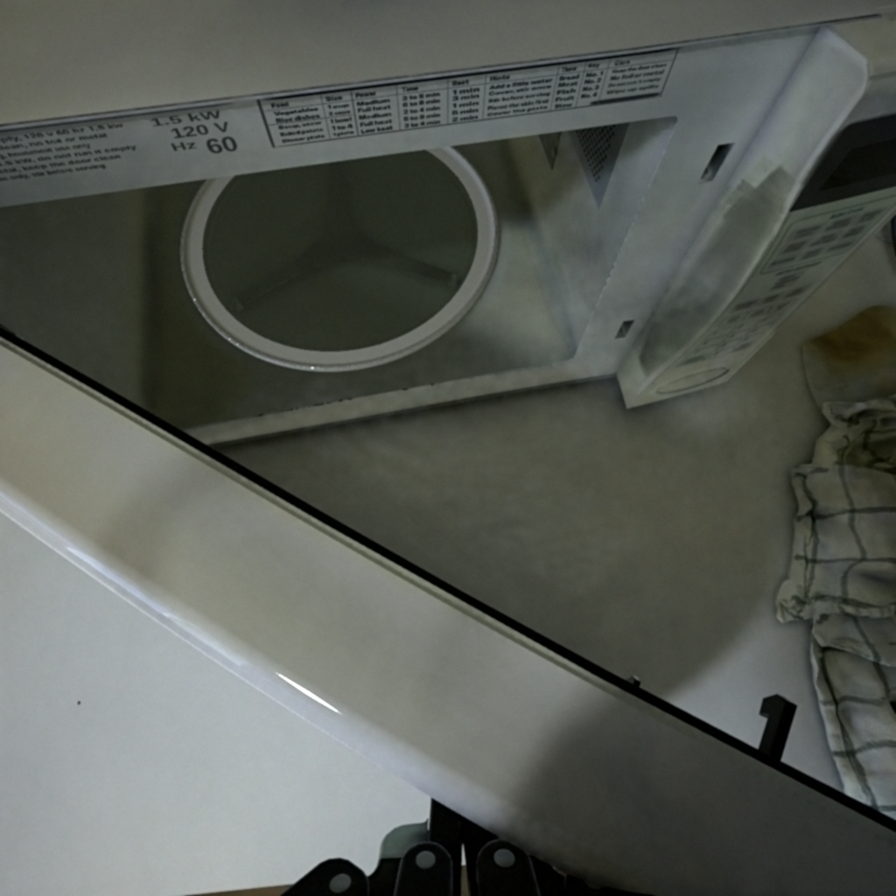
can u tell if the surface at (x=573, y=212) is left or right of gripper right
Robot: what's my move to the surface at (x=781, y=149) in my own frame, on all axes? 0.153 meters to the right, 0.240 meters up, 0.097 meters forward
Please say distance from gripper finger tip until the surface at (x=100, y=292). 0.404 meters
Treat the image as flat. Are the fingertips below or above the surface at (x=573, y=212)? below
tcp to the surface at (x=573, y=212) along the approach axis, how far 0.245 meters
